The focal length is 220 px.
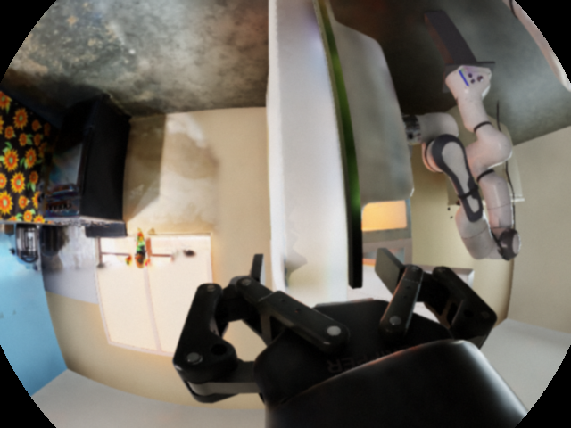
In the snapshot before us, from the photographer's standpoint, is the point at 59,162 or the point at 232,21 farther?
the point at 59,162

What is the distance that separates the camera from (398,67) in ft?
3.344

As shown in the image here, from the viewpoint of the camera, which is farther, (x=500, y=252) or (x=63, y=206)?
(x=63, y=206)

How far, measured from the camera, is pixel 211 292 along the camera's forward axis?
101mm

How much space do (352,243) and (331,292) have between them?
1.65 inches

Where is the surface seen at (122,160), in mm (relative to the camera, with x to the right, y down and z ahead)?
(-1264, -419, 1312)

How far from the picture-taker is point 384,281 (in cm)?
14.0

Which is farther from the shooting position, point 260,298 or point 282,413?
point 260,298

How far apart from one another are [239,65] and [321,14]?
1140 mm

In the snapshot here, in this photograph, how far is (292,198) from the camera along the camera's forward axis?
149mm

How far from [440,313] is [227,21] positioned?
120.6cm

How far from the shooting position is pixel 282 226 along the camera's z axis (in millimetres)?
149

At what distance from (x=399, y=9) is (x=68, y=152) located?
2.082 meters

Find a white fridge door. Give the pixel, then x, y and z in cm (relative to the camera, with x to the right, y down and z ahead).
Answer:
(361, 146), at (7.7, -6.8, 20.3)

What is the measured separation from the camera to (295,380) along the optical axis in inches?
2.14

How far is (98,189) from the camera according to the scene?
104.6 cm

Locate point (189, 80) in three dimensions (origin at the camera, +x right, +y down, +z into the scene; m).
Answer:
(-0.622, -0.865, 1.123)

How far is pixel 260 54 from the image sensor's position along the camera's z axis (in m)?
0.981
